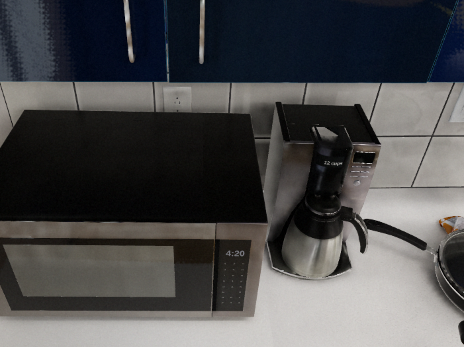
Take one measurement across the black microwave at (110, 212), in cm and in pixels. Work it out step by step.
True size ≈ 48.1 cm
Edge pixels: (110, 316), (111, 111)
Size in pixels = √((111 - 110)² + (316 - 111)²) = 205 px
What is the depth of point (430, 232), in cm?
124.0
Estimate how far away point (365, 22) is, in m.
0.663
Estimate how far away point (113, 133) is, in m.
1.012
